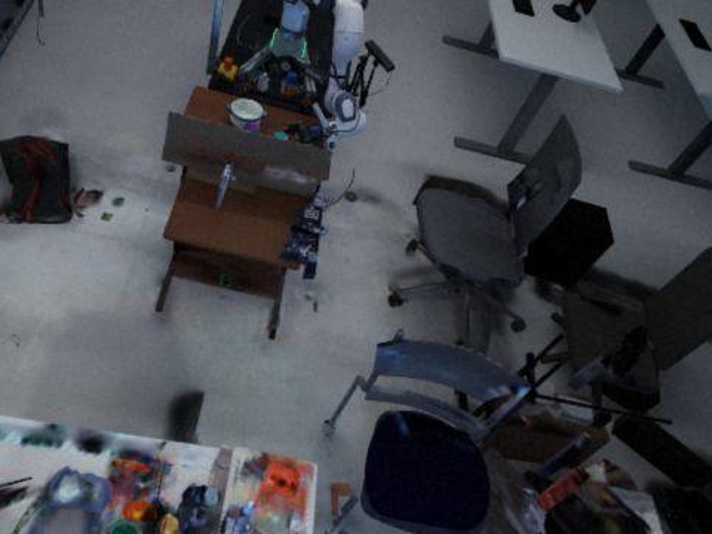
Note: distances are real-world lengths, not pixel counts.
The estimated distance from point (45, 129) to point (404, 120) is 2.17 m.
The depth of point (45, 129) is 3.17 m.
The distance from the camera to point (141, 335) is 2.62 m.
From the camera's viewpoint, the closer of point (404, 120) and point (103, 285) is point (103, 285).
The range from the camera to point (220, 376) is 2.61 m.
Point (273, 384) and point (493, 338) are 1.18 m apart.
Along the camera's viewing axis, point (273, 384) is 2.66 m out.
